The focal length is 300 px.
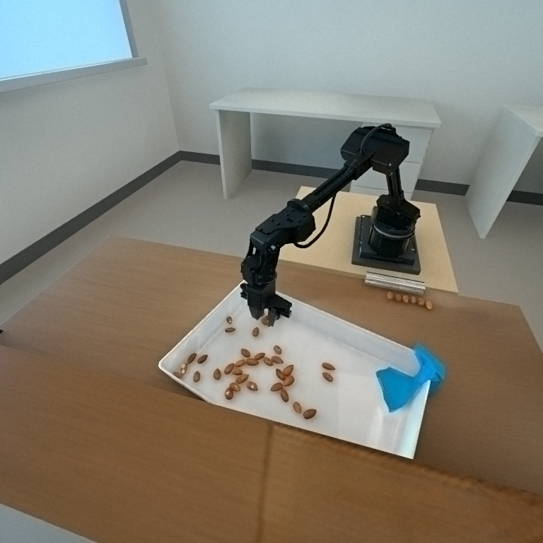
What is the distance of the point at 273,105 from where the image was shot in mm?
2077

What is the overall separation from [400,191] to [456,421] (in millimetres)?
450

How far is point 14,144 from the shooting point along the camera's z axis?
5.553 ft

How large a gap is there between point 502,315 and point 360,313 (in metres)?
0.29

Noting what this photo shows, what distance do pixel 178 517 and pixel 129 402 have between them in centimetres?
13.1

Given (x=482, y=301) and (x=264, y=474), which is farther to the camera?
(x=482, y=301)

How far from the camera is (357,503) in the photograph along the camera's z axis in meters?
0.28

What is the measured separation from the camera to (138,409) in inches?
13.38

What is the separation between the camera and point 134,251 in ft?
2.51

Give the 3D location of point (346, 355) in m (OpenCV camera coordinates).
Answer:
(0.132, 0.149, 0.532)

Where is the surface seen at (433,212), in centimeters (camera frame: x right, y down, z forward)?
(54.2, -19.7, 100.7)

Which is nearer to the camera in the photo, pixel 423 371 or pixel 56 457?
pixel 56 457

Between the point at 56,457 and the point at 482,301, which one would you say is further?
the point at 482,301

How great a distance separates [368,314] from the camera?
1.998 ft

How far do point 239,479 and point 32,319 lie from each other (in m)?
0.54

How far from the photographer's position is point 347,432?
1.423 ft

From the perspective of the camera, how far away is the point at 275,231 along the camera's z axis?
430mm
